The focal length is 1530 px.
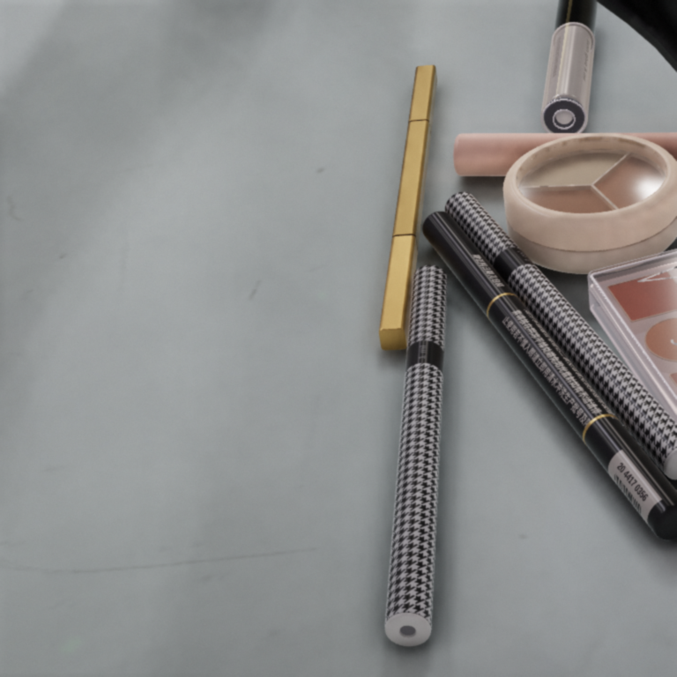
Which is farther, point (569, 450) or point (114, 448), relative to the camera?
point (114, 448)

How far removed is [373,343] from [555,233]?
0.190 ft

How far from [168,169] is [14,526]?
0.170 metres

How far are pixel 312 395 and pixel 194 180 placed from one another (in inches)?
5.03

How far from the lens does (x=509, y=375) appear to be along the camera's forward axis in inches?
15.45

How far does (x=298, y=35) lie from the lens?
0.578m

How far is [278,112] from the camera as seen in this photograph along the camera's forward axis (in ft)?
1.737

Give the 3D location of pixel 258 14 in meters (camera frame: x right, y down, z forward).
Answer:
(-0.031, -0.127, 0.599)

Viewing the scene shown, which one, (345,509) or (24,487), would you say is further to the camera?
(24,487)

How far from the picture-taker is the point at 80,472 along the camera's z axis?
1.269ft

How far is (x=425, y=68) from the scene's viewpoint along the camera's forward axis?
1.721 ft

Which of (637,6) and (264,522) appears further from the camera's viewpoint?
(264,522)

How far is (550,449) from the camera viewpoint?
36.7 centimetres

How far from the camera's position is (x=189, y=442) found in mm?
390

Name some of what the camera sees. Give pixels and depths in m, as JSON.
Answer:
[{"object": "gold pencil", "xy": [419, 154], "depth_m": 0.477}, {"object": "black cosmetic pen", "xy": [540, 361], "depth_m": 0.380}, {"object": "thin houndstooth pencil", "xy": [428, 368], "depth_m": 0.384}]

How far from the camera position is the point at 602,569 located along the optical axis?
33.3 cm

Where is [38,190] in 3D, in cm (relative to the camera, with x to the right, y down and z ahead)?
(-10.0, -4.9, 51.0)
